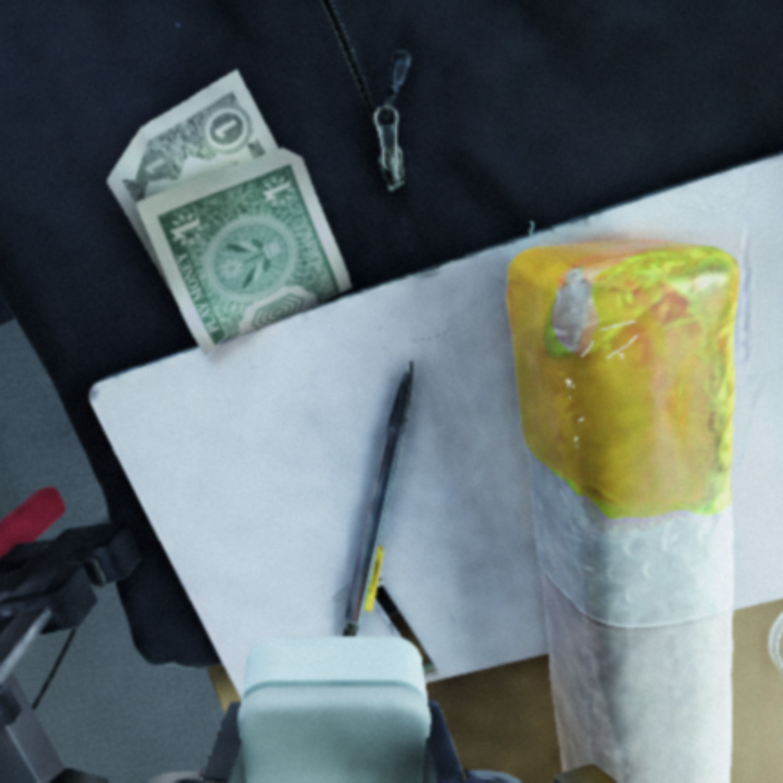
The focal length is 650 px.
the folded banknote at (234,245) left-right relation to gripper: Left.
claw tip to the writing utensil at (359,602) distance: 5.3in.
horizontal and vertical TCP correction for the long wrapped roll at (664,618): 4.6in to the right and 0.4in up.
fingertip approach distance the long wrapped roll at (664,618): 2.5in.
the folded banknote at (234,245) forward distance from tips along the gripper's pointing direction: 3.2in.
